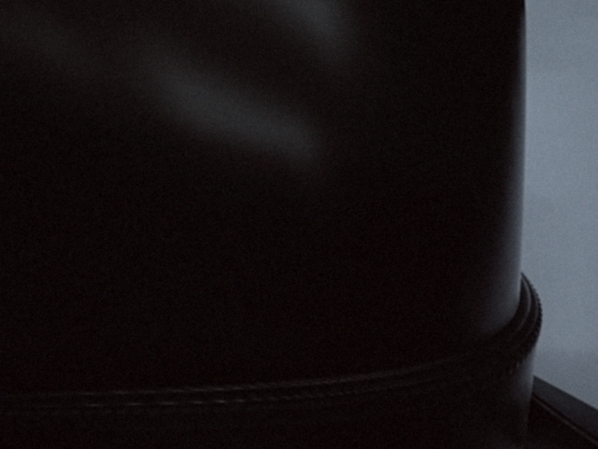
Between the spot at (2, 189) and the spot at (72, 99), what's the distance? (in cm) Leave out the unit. 1.0
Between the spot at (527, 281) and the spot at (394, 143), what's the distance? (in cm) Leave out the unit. 4.1
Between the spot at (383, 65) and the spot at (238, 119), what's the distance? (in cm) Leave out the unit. 1.5
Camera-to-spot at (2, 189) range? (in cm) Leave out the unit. 3.8
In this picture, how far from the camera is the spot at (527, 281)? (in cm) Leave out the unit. 6.9
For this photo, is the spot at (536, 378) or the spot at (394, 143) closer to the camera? spot at (394, 143)
